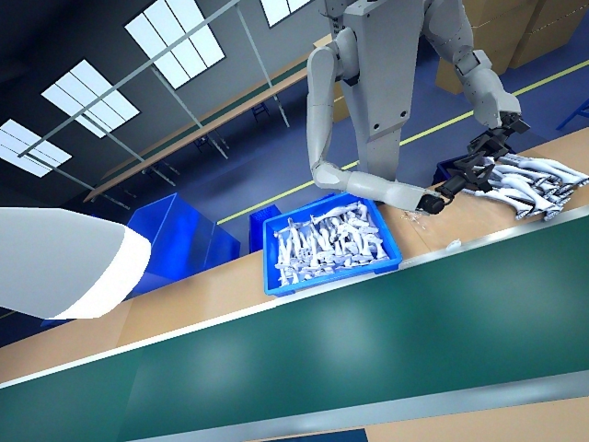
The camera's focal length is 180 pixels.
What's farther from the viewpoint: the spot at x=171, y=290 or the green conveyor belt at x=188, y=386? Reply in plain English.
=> The more distant is the spot at x=171, y=290.
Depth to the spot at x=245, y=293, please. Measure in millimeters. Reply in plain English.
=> About 1118 millimetres.
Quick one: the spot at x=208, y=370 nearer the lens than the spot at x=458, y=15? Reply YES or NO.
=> NO
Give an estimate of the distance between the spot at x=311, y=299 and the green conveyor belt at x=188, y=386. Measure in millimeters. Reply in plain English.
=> About 807 millimetres apart.
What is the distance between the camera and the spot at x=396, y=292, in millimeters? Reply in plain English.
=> Roughly 823 millimetres.
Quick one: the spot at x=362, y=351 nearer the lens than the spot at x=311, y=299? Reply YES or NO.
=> YES
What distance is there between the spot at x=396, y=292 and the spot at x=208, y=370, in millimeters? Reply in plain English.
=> It's about 1054 millimetres.
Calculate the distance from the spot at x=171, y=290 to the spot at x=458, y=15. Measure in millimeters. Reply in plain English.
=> Roughly 2138 millimetres in a straight line.
